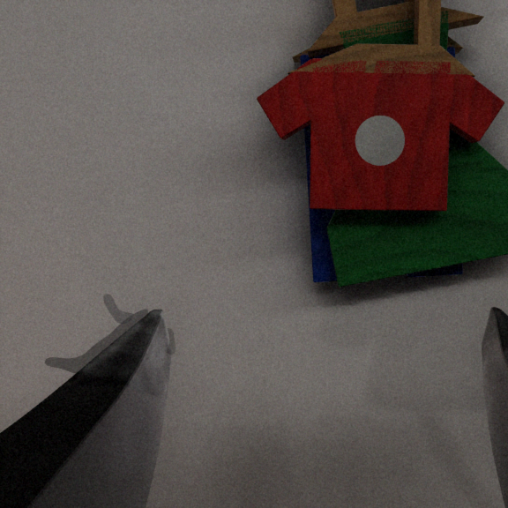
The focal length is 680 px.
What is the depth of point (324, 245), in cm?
15.4
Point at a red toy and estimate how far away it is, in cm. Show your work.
Location: (362, 112)
Endpoints: (310, 172), (476, 79)
Apparent span = √((476 − 310)² + (172 − 79)²) = 190 px
Actual span ≈ 3.8 cm
Depth = focal length × actual span / apparent span = 680 × 3.8 / 190 = 13.6 cm
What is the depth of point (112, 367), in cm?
9.5
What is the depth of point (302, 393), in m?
0.165
